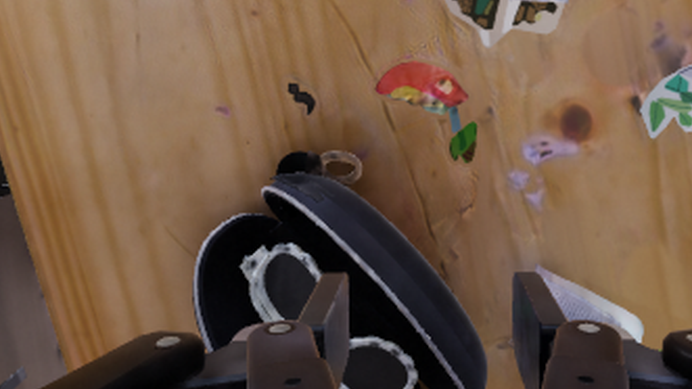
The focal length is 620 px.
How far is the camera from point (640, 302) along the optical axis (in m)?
0.37

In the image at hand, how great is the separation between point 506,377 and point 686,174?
16.6 centimetres

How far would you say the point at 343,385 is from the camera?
34.9 cm

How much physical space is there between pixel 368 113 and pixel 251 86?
0.220 feet

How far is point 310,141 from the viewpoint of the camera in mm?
357

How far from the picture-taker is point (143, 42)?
34.9 centimetres

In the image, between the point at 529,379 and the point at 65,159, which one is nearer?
the point at 529,379

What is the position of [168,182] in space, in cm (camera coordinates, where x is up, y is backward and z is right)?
(0.7, -36.3, -9.8)

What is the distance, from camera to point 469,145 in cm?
35.5

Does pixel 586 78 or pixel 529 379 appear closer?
pixel 529 379

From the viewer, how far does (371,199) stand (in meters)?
0.36

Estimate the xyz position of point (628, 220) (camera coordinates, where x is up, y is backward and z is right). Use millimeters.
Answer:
(-16, -361, 172)

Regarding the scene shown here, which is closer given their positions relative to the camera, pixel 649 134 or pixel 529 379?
pixel 529 379

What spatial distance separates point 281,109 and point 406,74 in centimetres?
7.4

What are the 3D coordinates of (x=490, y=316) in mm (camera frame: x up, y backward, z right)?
(-74, -373, 88)

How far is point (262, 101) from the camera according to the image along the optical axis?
353 mm

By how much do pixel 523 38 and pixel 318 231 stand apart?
16.2 centimetres

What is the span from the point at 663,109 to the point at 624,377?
0.31 metres

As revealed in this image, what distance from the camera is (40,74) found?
13.92 inches

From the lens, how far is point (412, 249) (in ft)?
1.00

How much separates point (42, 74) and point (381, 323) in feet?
0.76
